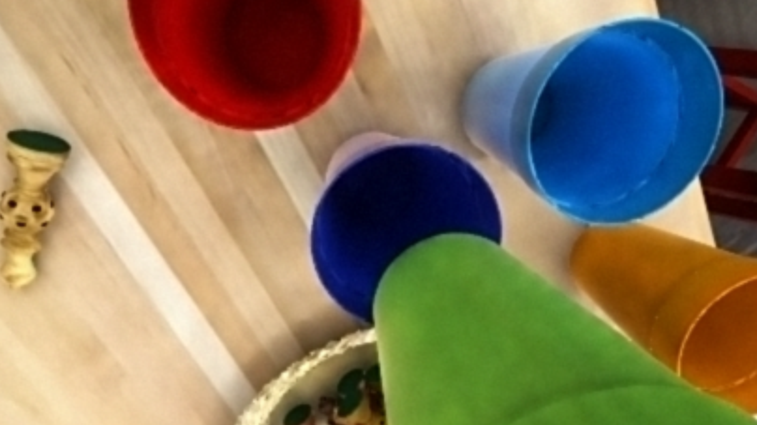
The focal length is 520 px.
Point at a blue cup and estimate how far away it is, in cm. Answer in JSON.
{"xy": [615, 163], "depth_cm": 28.6}
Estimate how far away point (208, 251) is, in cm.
38.4
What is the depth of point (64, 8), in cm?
32.2
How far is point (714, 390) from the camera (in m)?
0.310
